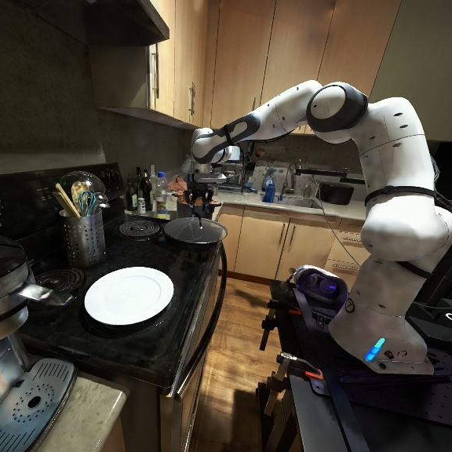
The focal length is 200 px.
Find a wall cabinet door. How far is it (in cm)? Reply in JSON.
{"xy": [186, 11], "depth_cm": 115.1}
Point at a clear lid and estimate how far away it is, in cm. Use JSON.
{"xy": [198, 234], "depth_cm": 88.9}
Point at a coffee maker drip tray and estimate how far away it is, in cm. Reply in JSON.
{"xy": [38, 404], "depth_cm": 34.9}
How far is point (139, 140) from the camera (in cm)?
142.1
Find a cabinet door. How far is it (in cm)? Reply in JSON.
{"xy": [253, 239], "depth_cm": 189.5}
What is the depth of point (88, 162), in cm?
100.0
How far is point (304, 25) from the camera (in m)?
1.467
